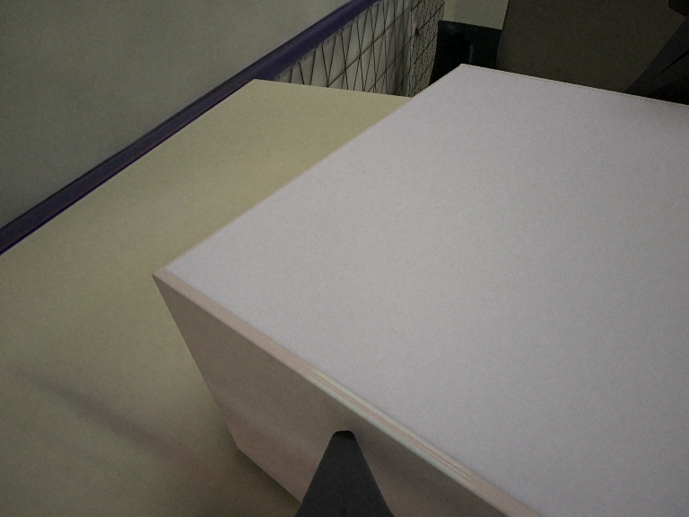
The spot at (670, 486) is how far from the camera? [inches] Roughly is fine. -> Depth: 3 in.
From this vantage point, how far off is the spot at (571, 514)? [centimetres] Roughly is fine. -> Close to 8 cm.
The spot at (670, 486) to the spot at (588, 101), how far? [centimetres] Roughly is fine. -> Approximately 19 cm.
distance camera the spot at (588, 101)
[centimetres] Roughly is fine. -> 21 cm, roughly.
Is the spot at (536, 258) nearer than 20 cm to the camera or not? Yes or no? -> Yes.
